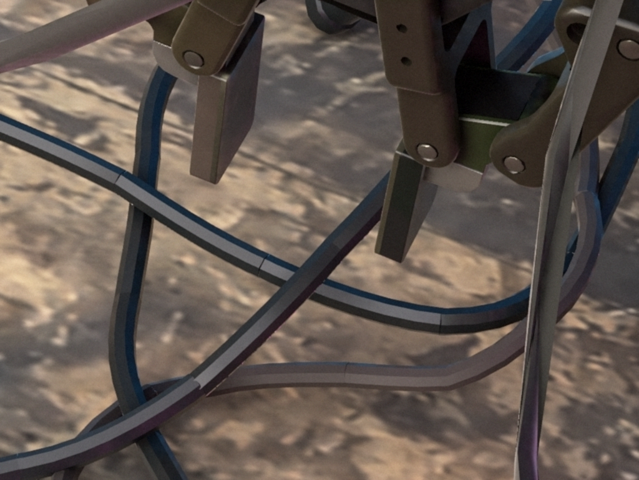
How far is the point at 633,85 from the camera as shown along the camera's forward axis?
0.487 meters

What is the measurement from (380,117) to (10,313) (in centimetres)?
18.6

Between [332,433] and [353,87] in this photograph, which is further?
[353,87]

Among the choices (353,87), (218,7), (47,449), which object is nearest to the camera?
(218,7)

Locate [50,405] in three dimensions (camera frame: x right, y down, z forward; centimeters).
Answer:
(-7.9, 4.9, 74.5)

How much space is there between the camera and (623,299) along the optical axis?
0.822m

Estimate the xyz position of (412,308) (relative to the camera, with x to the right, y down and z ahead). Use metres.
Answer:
(0.027, 0.020, 0.727)

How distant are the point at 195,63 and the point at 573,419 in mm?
266

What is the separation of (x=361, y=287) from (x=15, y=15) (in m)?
0.215

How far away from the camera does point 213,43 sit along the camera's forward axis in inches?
20.81

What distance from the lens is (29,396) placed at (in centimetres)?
74.8

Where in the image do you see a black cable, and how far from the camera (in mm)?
(64, 155), 767 mm

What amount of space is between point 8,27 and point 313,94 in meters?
0.120

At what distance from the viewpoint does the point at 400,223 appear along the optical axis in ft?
1.810

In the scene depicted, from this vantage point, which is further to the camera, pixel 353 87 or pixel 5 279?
pixel 353 87

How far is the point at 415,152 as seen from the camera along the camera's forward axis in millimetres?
528

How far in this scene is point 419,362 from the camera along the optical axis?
2.562 ft

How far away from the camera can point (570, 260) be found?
75.5cm
